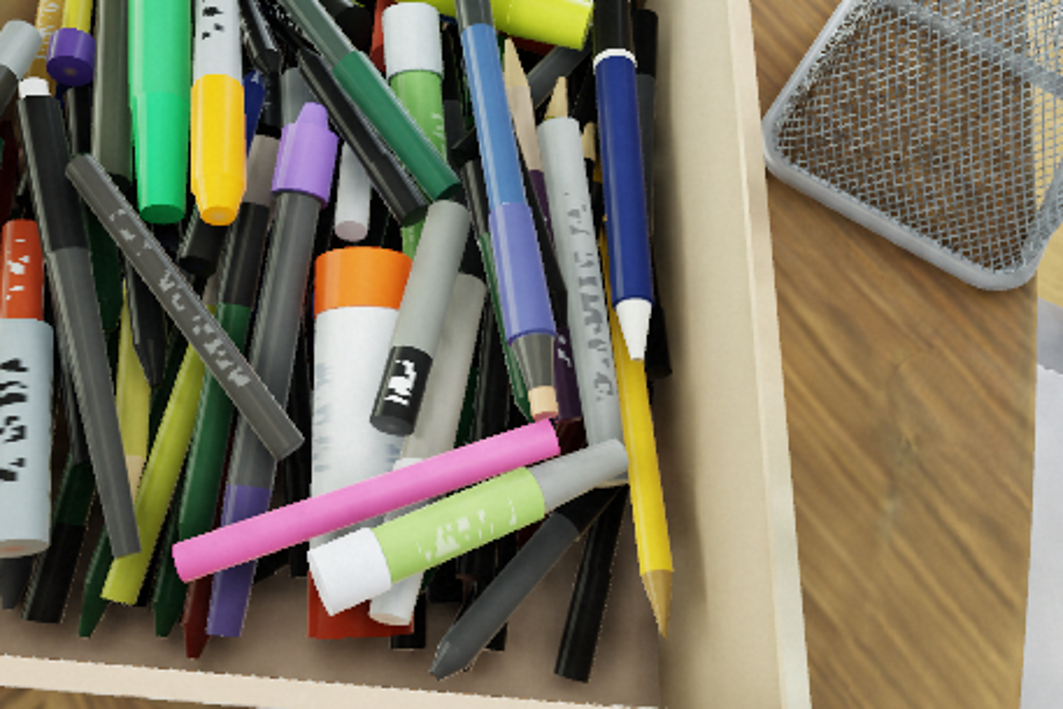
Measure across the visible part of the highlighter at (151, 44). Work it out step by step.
Physical span: about 1.5 cm
Endpoints: (130, 45), (190, 44)
Apparent span = sqrt((190 - 130)^2 + (45 - 44)^2) = 60 px
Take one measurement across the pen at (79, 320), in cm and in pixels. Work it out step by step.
Physical span: about 12.3 cm
Endpoints: (31, 79), (127, 557)
Apparent span = sqrt((127 - 31)^2 + (557 - 79)^2) = 488 px
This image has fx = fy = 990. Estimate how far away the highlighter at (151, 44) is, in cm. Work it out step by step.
Distance from the camera = focal length * physical span / apparent span = 990 * 1.5 / 60 = 24.8 cm
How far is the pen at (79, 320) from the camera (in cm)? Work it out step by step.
Distance from the camera = focal length * physical span / apparent span = 990 * 12.3 / 488 = 25.0 cm
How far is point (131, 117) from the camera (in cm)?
26.3
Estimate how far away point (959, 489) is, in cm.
29.2
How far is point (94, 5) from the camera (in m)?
0.29
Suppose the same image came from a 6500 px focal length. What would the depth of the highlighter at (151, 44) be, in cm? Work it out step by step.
Distance from the camera = focal length * physical span / apparent span = 6500 * 1.5 / 60 = 162.5 cm
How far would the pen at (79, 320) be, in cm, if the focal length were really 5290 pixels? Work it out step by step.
Distance from the camera = focal length * physical span / apparent span = 5290 * 12.3 / 488 = 133.3 cm
